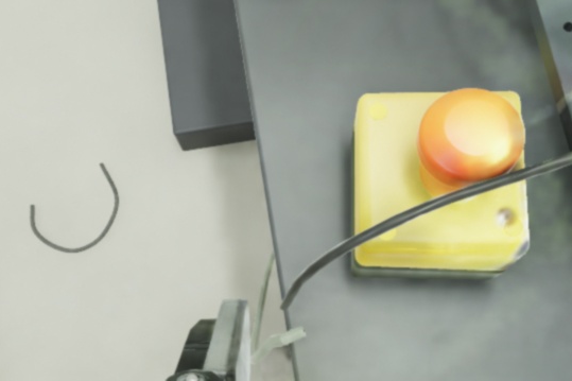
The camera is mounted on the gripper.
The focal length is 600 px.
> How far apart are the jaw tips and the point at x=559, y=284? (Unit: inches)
6.4 in
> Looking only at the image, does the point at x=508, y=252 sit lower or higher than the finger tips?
higher
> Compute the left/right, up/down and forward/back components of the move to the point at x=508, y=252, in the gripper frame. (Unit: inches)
right: 2.3 in, down: 0.5 in, forward: 3.1 in
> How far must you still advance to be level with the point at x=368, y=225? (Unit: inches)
3.3 in
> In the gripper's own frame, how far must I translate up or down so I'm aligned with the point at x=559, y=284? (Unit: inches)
down: 1.7 in
